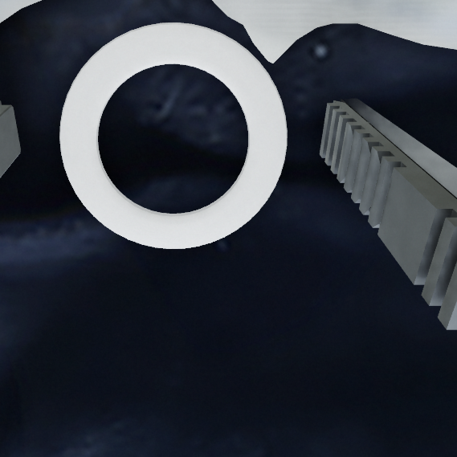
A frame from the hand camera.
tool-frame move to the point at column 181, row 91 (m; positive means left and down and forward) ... [-0.002, -0.004, +0.016]
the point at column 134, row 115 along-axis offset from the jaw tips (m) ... 0.014
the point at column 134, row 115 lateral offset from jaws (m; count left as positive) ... +0.010
